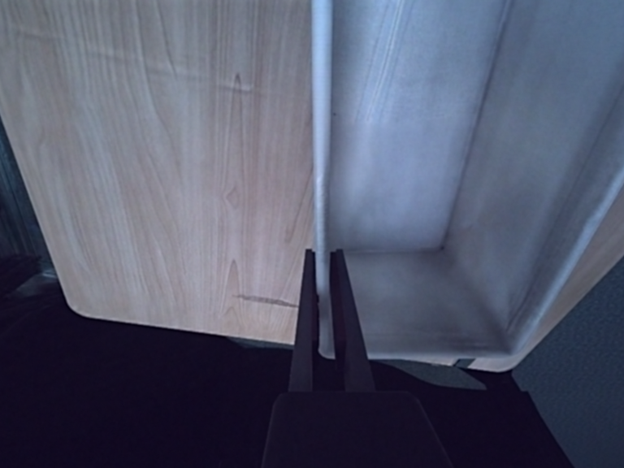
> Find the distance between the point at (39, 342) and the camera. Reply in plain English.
The camera is 40.0 inches from the point at (39, 342).
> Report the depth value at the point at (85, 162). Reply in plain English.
Maybe 9.6 inches.
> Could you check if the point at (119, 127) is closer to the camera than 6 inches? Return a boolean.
false
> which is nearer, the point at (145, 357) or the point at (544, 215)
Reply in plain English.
Looks like the point at (544, 215).
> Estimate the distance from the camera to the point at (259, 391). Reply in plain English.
Depth: 48.0 inches.
